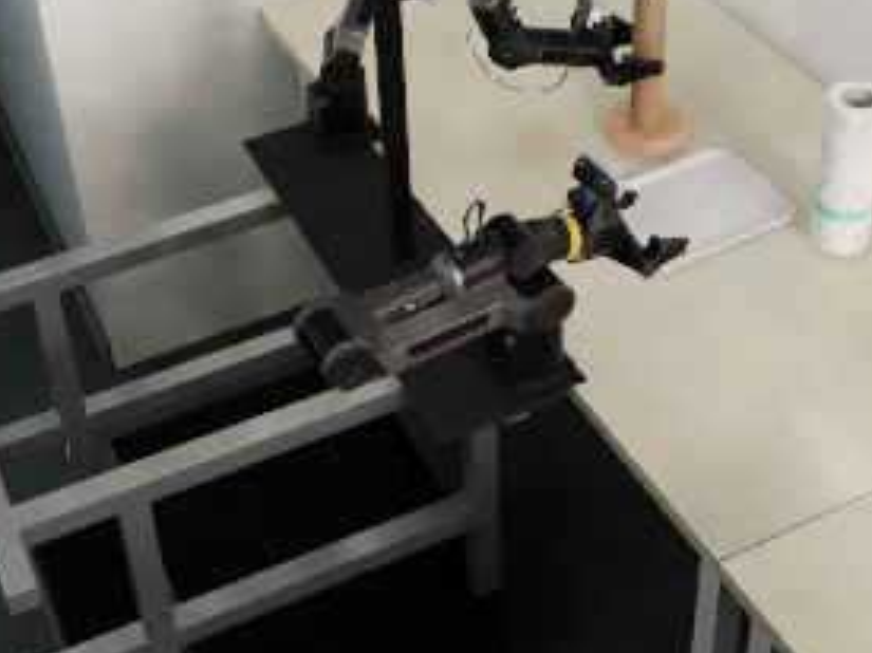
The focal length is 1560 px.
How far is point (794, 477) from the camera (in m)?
1.885
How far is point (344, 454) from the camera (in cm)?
237.9
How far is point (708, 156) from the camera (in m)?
2.395
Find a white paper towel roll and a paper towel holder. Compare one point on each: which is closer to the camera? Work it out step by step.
White paper towel roll: pixel (848, 217), depth ≈ 216.1 cm
Paper towel holder: pixel (626, 137), depth ≈ 242.2 cm
Depths: 216.1 < 242.2
Closer: white paper towel roll
